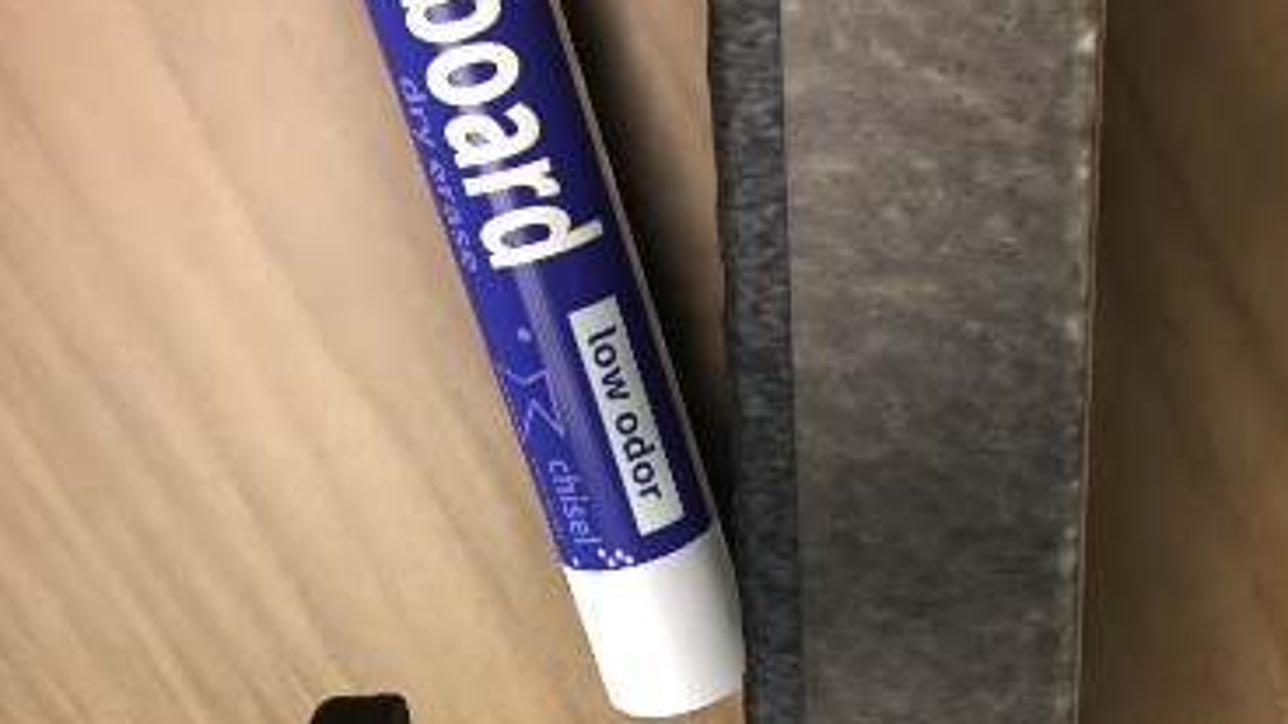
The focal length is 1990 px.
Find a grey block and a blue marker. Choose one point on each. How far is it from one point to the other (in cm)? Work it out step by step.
Grey block: at (894, 232), depth ≈ 15.6 cm
Blue marker: at (568, 403), depth ≈ 19.9 cm
Gap in the image plane ≈ 3.3 cm
Depth gap = 19.9 - 15.6 = 4.3 cm
Total distance = √(gap in the image plane² + depth gap²) = √(3.3² + 4.3²) = 5.4 cm
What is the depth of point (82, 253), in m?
0.210
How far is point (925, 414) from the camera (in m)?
0.163
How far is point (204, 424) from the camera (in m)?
0.219
